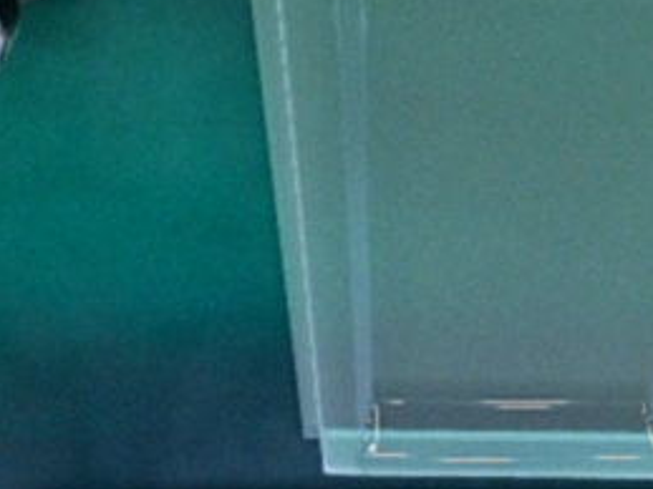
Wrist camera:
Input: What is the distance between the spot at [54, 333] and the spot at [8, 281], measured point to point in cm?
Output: 2.2
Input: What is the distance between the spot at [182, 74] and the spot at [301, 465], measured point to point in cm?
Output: 14.8
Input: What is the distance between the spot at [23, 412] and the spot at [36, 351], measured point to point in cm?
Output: 3.1
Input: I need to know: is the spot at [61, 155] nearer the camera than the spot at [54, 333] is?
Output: yes
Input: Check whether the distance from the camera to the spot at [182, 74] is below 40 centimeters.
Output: yes
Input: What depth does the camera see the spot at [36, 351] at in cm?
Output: 26.3
